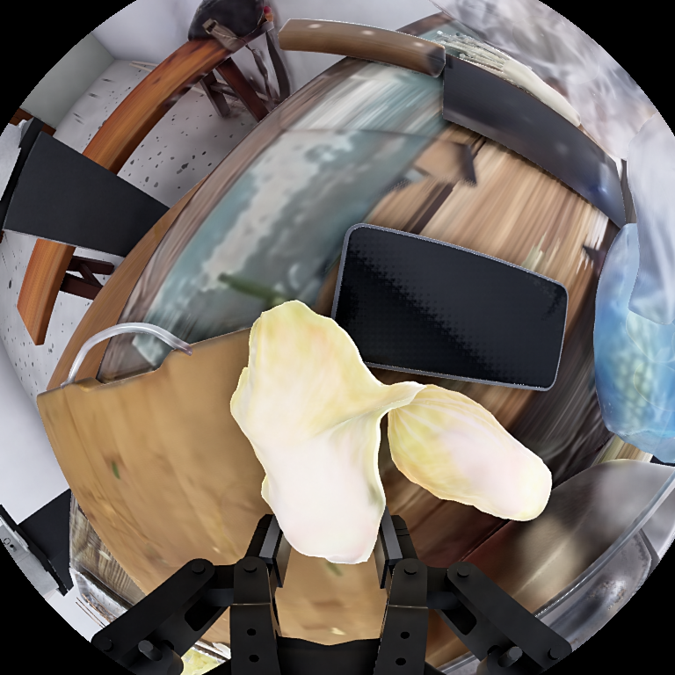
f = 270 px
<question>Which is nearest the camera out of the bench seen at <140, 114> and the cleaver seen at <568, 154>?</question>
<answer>The cleaver is in front.</answer>
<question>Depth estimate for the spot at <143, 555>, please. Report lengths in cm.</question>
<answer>The camera is 13.1 centimeters from the spot at <143, 555>.</answer>
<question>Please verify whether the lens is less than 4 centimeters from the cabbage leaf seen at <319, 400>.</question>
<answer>no</answer>
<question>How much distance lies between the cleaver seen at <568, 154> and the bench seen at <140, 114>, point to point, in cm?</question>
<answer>Estimated: 78.9 centimeters.</answer>
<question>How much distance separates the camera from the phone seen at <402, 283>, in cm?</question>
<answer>Its depth is about 12.8 centimeters.</answer>
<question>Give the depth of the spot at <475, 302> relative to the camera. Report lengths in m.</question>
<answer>The camera is 0.128 meters from the spot at <475, 302>.</answer>
